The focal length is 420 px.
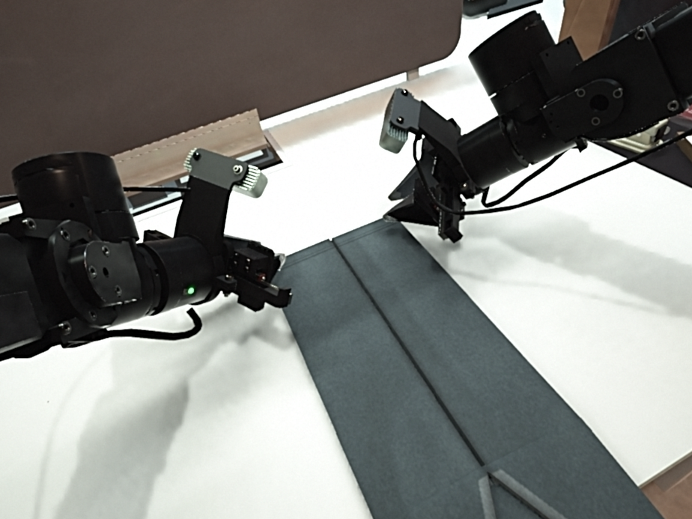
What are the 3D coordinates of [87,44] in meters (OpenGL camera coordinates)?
(-0.341, 0.283, -0.546)

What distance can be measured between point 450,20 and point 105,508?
833 mm

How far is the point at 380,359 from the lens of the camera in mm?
366

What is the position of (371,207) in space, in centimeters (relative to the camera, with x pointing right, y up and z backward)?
(3.3, 6.7, -53.4)

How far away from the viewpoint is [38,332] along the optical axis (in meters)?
0.176

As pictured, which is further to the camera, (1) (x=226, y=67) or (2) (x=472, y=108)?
(2) (x=472, y=108)

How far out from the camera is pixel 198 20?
1.910 ft

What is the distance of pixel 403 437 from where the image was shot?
316mm

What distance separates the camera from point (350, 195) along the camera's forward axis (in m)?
0.557

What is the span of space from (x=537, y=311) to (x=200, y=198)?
12.47 inches

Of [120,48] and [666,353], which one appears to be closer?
[666,353]

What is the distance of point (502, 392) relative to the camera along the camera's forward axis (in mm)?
331

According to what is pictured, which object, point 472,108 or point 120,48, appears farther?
point 472,108

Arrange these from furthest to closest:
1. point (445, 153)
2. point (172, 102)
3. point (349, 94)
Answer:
point (349, 94)
point (172, 102)
point (445, 153)

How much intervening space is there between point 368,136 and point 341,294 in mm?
333

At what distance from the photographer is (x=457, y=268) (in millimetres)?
441

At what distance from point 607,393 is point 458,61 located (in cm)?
69.5

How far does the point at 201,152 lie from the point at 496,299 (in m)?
0.302

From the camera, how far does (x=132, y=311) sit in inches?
11.26

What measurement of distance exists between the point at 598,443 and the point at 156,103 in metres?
0.672

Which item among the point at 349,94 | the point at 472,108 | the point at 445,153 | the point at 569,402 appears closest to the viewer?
the point at 569,402

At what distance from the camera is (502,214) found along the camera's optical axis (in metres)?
0.490

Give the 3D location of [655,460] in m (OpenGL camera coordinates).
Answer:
(0.214, -0.139, -0.292)
